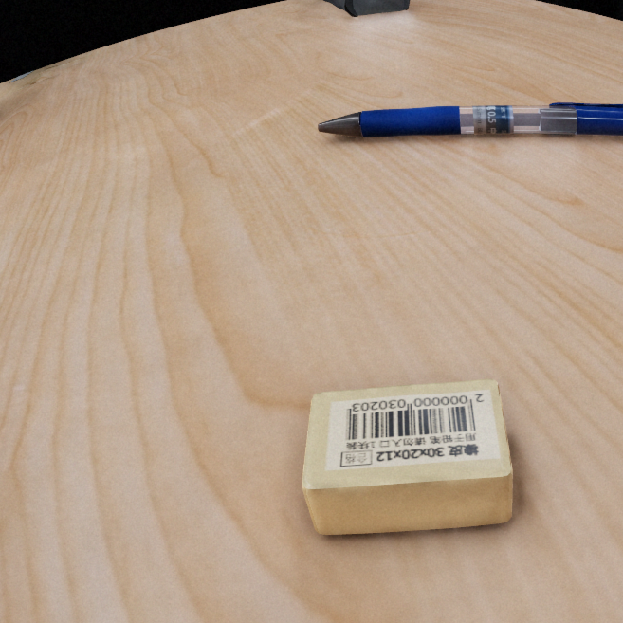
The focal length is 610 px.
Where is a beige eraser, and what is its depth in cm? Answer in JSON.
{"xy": [462, 476], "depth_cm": 8.4}
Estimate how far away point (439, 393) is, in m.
0.097
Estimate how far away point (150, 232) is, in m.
0.193
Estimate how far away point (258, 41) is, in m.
0.449
